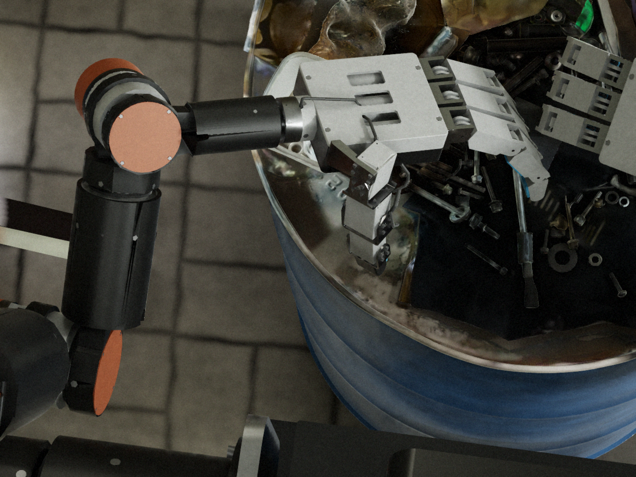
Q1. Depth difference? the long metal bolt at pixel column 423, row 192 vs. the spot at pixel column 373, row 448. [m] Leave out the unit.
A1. 0.48

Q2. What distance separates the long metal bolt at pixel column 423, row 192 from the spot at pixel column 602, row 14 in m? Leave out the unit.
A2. 0.25

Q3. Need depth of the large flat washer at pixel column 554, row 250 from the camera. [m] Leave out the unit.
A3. 1.90

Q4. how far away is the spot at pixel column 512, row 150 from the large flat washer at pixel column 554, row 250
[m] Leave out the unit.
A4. 0.15

